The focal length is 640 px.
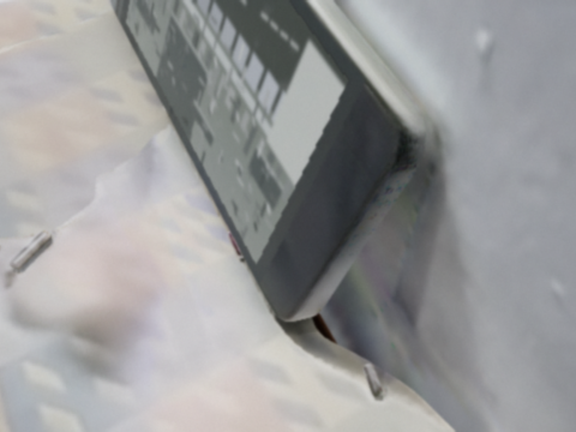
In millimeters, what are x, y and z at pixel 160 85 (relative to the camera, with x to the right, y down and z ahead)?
(-41, -42, 208)

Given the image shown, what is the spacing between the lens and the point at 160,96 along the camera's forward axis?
0.684 feet

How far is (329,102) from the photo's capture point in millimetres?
136

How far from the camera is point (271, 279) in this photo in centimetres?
16.4

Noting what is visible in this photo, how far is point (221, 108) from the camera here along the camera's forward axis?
175 millimetres

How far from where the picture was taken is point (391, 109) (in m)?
0.121

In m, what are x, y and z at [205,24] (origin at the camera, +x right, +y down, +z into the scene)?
(-0.023, -0.053, 0.177)

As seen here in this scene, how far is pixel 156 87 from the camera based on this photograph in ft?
0.689

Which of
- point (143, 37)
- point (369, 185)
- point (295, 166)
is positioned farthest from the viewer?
point (143, 37)

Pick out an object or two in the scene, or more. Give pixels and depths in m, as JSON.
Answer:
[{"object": "phone", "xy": [294, 107], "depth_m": 0.147}]

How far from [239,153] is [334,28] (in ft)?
0.159

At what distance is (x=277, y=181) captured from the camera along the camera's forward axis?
156 mm

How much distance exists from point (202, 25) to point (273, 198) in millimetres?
56

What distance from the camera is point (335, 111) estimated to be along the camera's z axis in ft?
0.440

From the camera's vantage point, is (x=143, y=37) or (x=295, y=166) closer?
(x=295, y=166)

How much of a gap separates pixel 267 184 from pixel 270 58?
0.101ft

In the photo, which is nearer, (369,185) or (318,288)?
(369,185)
